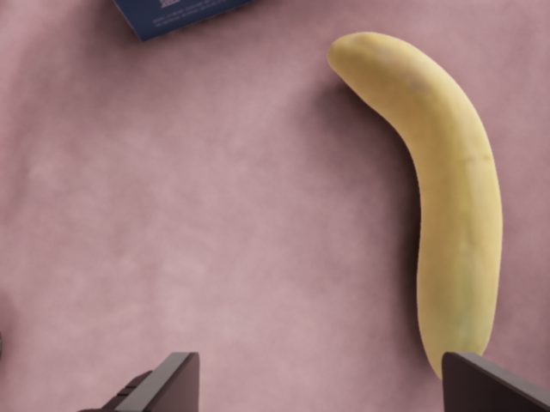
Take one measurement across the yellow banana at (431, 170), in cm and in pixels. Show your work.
True size ≈ 16.0 cm
Edges: (386, 35), (488, 341)
Size in pixels = sqrt((488 - 386)^2 + (341 - 35)^2) = 323 px
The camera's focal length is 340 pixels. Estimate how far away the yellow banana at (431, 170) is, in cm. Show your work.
Distance = focal length * true size / size in pixels = 340 * 16.0 / 323 = 16.8 cm
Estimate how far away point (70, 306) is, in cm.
18.9
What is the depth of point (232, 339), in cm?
19.0
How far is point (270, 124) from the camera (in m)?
0.204
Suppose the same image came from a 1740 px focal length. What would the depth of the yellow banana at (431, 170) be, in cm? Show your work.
Distance = focal length * true size / size in pixels = 1740 * 16.0 / 323 = 86.2 cm
